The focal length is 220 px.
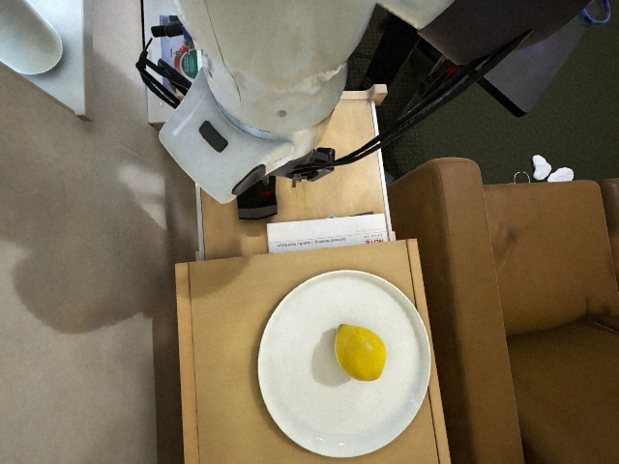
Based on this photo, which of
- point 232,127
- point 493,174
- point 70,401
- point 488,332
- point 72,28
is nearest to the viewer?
point 232,127

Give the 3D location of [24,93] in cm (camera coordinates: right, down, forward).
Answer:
(-31.2, -15.2, 24.4)

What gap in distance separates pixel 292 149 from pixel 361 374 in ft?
0.93

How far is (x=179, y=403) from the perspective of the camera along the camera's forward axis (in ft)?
1.61

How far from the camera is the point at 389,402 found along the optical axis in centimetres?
34.6

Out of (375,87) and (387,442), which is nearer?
(387,442)

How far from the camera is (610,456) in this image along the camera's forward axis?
0.38 meters

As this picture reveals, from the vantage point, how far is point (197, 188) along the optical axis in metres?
0.39

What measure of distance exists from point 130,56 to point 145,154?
19.1cm

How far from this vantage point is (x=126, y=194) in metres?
0.39

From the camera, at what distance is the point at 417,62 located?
1.28 meters

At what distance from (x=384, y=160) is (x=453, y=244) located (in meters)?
0.85

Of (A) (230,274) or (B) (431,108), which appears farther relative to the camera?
(A) (230,274)

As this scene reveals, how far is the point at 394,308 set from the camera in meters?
0.36

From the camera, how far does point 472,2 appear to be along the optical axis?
101 mm

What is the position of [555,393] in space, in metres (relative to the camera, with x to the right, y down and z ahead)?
(0.541, 0.356, 0.489)

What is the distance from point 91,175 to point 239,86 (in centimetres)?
35.1

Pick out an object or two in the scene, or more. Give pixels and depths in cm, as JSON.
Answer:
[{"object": "yellow lemon", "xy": [356, 351], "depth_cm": 28.7}]
